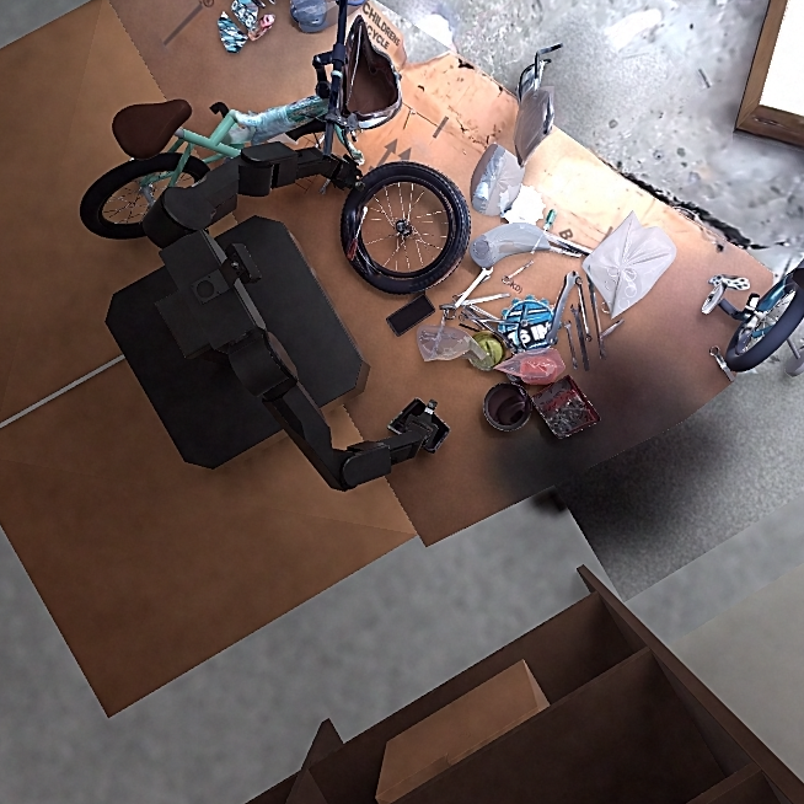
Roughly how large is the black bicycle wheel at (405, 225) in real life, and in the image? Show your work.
True span ≈ 43.4 cm
Opposite edges: (405, 159), (405, 293)
Span in pixels = 293 − 159 = 134 px
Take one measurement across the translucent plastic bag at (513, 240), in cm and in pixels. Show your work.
True span ≈ 26.2 cm
Opposite edges: (469, 254), (543, 231)
Span in pixels = √((543 − 469)² + (254 − 231)²) = 77 px
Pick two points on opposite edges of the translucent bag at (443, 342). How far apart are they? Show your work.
True span ≈ 20.2 cm
Opposite edges: (417, 343), (476, 341)
Span in pixels = √((476 − 417)² + (343 − 341)²) = 59 px
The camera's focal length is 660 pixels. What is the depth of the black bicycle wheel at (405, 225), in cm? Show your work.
Distance = focal length × true span / span in pixels = 660 × 43.4 / 134 = 213.8 cm
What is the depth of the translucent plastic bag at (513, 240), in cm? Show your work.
Distance = focal length × true span / span in pixels = 660 × 26.2 / 77 = 224.6 cm
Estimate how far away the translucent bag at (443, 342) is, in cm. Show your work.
Distance = focal length × true span / span in pixels = 660 × 20.2 / 59 = 226.0 cm
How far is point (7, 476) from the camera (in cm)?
218.4
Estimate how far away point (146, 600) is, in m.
2.178
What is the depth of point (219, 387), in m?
1.966
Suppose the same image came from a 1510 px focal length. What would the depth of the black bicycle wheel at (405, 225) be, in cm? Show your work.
Distance = focal length × true span / span in pixels = 1510 × 43.4 / 134 = 489.1 cm
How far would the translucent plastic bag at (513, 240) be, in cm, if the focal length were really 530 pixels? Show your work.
Distance = focal length × true span / span in pixels = 530 × 26.2 / 77 = 180.3 cm
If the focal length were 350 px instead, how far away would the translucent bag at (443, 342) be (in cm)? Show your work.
Distance = focal length × true span / span in pixels = 350 × 20.2 / 59 = 119.8 cm
